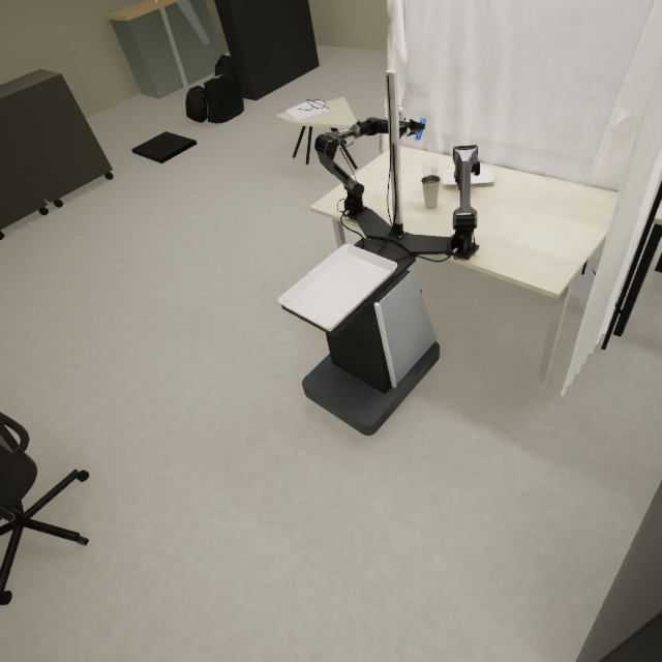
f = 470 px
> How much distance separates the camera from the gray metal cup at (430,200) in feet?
The distance from the camera to the gray metal cup at (430,200) is 7.5 feet.
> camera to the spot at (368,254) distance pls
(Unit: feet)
The depth of the spot at (368,254) is 6.9 feet.
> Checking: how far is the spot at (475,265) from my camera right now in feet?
The depth at the spot at (475,265) is 6.6 feet.
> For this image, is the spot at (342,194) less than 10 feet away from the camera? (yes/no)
yes
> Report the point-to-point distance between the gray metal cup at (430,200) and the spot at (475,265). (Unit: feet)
The straight-line distance between the gray metal cup at (430,200) and the spot at (475,265) is 1.6 feet.
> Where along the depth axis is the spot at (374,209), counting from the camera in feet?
The distance between the lens and the spot at (374,209) is 8.0 feet.
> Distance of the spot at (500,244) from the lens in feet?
Looking through the camera, the spot at (500,244) is about 6.8 feet away.
